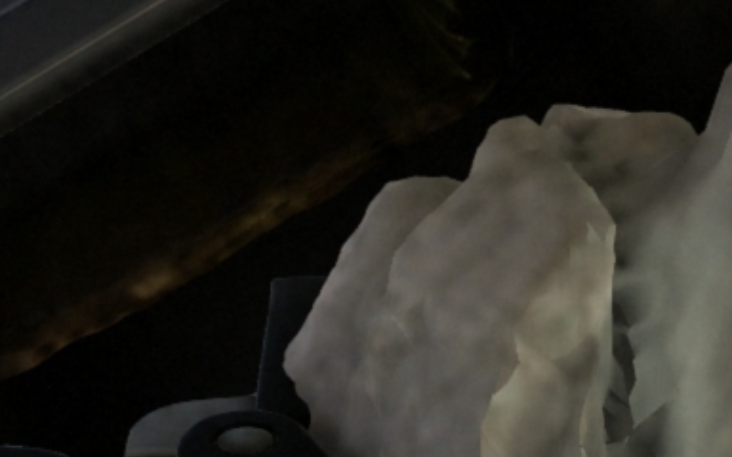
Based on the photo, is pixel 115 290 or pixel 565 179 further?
pixel 115 290

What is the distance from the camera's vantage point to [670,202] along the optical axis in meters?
0.113

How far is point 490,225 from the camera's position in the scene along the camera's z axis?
0.330 ft

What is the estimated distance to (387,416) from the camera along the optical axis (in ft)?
0.348

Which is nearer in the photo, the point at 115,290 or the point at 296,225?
the point at 115,290

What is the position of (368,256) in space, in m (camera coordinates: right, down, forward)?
(0.000, 0.003, 0.133)

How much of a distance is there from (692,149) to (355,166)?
22.95 inches

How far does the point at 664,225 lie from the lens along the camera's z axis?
0.364 ft

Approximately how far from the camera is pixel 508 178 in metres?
0.109

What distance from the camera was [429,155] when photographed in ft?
2.921

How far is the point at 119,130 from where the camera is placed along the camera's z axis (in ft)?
2.335

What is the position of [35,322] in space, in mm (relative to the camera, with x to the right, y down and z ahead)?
(-170, 48, 716)

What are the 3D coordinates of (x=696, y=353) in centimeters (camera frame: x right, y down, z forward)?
(2.2, 0.8, 9.5)

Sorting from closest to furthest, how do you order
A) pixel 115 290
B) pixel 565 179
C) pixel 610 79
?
pixel 565 179 < pixel 115 290 < pixel 610 79

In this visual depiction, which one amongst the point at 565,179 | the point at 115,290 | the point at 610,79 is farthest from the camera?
the point at 610,79

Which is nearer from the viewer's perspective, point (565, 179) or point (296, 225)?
point (565, 179)

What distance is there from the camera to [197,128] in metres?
0.704

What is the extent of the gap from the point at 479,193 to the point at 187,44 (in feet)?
2.015

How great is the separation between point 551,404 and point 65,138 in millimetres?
653

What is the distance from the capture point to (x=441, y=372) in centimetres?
9.6

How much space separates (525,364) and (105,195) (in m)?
0.640

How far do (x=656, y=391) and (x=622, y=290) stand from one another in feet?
0.039

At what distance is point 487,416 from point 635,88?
2.382 ft
